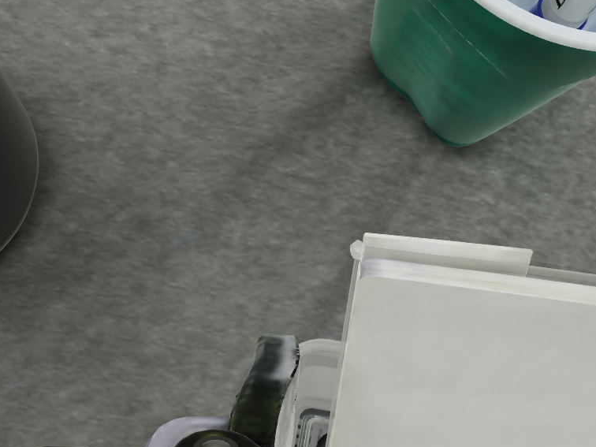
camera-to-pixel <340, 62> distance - 0.296 metres
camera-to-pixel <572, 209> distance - 0.298 metres
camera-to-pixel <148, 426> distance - 0.268 metres
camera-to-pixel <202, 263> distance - 0.281 metres
